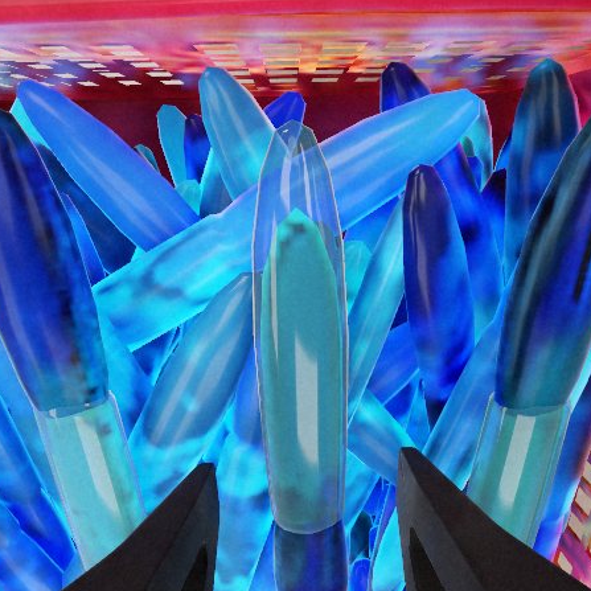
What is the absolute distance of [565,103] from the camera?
0.10m

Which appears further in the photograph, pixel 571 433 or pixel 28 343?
pixel 571 433

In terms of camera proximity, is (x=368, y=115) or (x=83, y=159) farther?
(x=368, y=115)

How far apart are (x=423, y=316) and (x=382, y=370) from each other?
27 mm

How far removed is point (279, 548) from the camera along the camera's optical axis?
11.7 cm

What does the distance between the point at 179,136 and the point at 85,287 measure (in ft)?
0.21

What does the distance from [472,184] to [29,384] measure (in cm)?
8.6

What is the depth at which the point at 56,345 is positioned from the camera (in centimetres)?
9.4

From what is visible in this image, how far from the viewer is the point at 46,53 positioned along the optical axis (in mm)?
105

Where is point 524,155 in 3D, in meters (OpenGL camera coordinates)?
(0.042, 0.025, -0.104)

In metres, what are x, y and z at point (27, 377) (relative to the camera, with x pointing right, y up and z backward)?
(-0.046, -0.014, -0.097)

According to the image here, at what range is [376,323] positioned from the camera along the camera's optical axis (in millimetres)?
102

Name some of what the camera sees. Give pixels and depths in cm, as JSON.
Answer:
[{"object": "blue capsule-shaped stick", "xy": [41, 316], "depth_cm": 9.1}]

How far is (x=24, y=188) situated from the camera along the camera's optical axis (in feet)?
0.28

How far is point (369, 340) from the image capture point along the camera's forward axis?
4.09 inches

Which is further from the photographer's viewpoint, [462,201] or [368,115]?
[368,115]

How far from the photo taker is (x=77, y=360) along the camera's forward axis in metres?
0.10

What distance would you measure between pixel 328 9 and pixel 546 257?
48 millimetres
